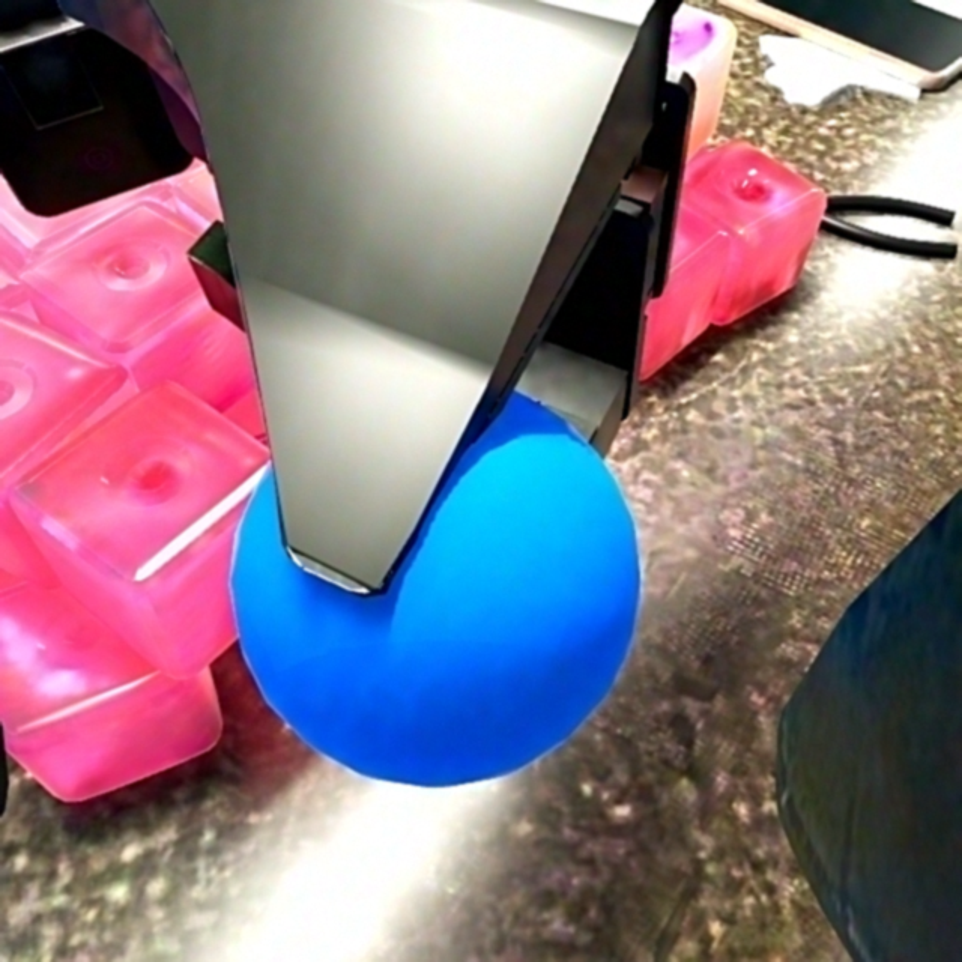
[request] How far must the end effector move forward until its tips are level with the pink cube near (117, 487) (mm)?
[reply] approx. 156 millimetres
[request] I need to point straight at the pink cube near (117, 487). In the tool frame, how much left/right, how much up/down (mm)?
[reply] 85 millimetres left and 13 millimetres down
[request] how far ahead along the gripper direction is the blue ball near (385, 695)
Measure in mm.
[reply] approx. 15 millimetres
